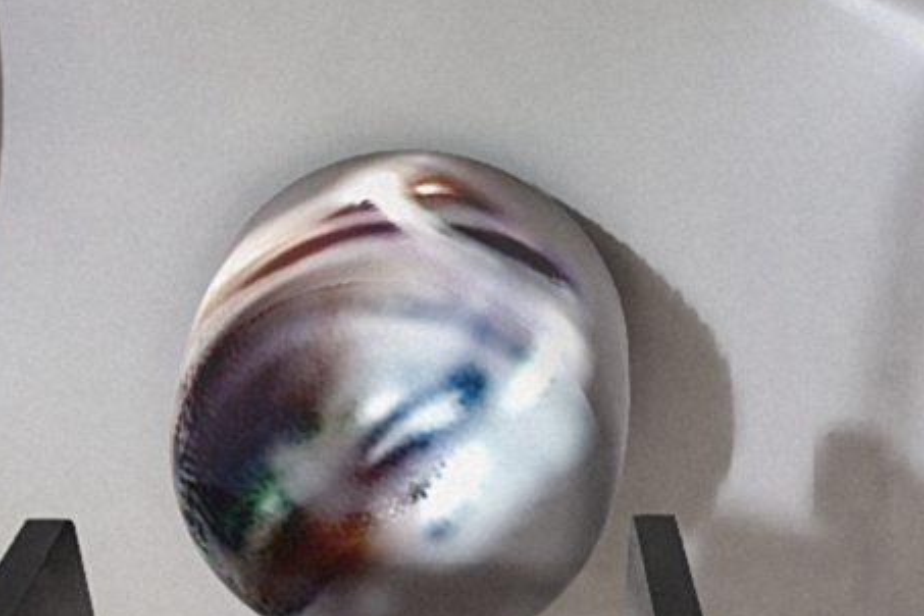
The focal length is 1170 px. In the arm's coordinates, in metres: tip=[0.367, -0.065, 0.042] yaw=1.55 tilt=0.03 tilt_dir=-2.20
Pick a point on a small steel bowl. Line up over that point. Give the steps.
Small steel bowl: at (394, 366)
Where the gripper would land: (367, 498)
Gap right in the picture ≈ 0.005 m
Gap up in the picture ≈ 0.025 m
Picture right, in the arm's axes = (cos(yaw), sin(yaw)) = (cos(1.55), sin(1.55)) = (0.021, 1.000)
Picture up, in the arm's axes = (-sin(yaw), cos(yaw)) = (-1.000, 0.021)
Move = gap right * picture right + gap up * picture up = 0.005 * (0.021, 1.000) + 0.025 * (-1.000, 0.021) = (-0.025, 0.006) m
Target = tip + move = (0.367, -0.065) + (-0.025, 0.006) = (0.342, -0.059) m
Distance to move = sqrt((-0.025)^2 + 0.006^2) = 0.026 m
Lined up before the move (within 0.02 m)? 0.026 >= 0.02, so no
